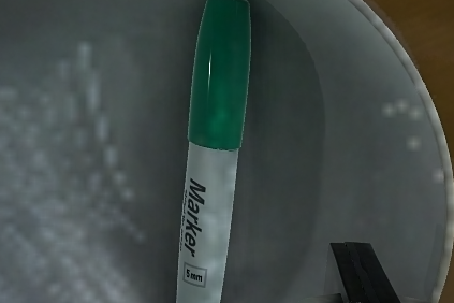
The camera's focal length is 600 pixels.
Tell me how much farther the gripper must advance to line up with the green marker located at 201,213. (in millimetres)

about 60mm

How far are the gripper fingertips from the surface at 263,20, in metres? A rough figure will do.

about 0.11m

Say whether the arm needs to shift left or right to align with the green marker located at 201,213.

left

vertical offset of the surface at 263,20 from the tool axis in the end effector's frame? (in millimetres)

up 67mm

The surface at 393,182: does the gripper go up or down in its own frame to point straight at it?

up

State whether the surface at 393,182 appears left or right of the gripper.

right

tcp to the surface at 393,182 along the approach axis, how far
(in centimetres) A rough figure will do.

about 6cm

